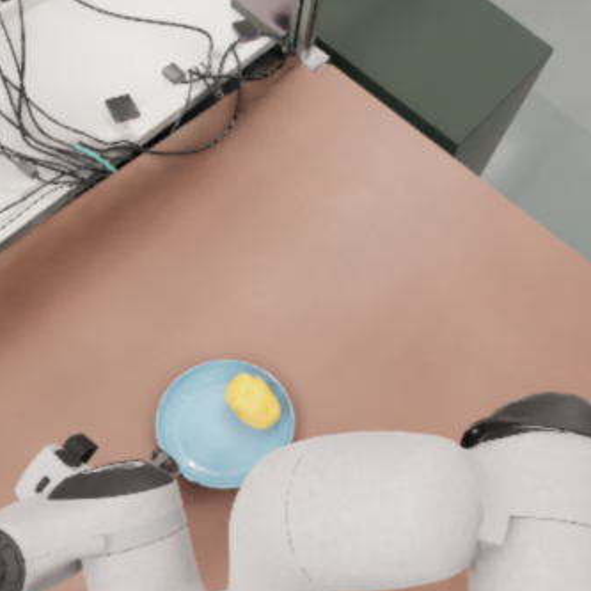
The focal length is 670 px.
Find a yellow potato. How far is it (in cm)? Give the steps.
Position in the image: (258, 412)
Endpoints: (231, 379), (275, 423)
Span in the image = √((275 − 231)² + (423 − 379)²) = 62 px
Real span ≈ 9.2 cm
Distance from the camera = focal length × real span / span in the image = 670 × 9.2 / 62 = 99.4 cm
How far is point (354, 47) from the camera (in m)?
1.499
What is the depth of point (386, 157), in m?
1.316
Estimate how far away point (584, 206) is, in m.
2.433
